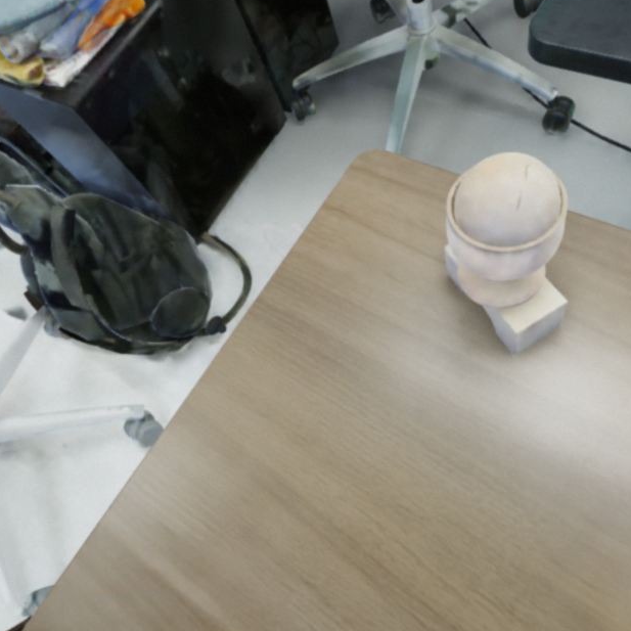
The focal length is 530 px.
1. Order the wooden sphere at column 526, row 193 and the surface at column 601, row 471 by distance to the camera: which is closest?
The wooden sphere at column 526, row 193.
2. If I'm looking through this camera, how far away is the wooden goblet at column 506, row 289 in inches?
9.8 inches.
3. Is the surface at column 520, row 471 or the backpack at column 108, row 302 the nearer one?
The surface at column 520, row 471.
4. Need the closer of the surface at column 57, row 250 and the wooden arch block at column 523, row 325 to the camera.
The wooden arch block at column 523, row 325.
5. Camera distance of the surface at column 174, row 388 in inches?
45.5 inches.
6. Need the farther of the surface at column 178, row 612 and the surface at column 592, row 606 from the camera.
The surface at column 178, row 612.
